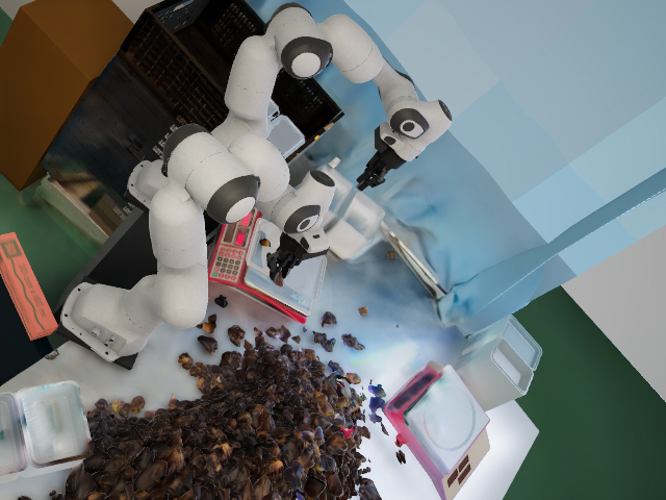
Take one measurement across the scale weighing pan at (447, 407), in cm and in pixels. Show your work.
Real size ~ 22.5 cm
Edge pixels: (424, 387), (469, 448)
Size in pixels = sqrt((469 - 424)**2 + (448 - 387)**2) = 76 px
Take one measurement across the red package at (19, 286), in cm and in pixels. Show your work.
Real size ~ 8.0 cm
Edge pixels: (8, 292), (36, 279)
Size in pixels = sqrt((36 - 8)**2 + (292 - 279)**2) = 31 px
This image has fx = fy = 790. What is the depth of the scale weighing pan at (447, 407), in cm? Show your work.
Distance from the camera = focal length * real size / size in pixels = 790 * 22.5 / 76 = 233.9 cm
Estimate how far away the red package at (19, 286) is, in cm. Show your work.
Distance from the camera = focal length * real size / size in pixels = 790 * 8.0 / 31 = 203.9 cm
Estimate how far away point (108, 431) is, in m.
1.84
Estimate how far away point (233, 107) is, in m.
1.94
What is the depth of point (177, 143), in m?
1.50
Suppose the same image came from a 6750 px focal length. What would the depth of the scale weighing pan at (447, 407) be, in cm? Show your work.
Distance from the camera = focal length * real size / size in pixels = 6750 * 22.5 / 76 = 1998.4 cm
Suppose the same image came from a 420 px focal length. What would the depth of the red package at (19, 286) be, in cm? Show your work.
Distance from the camera = focal length * real size / size in pixels = 420 * 8.0 / 31 = 108.4 cm
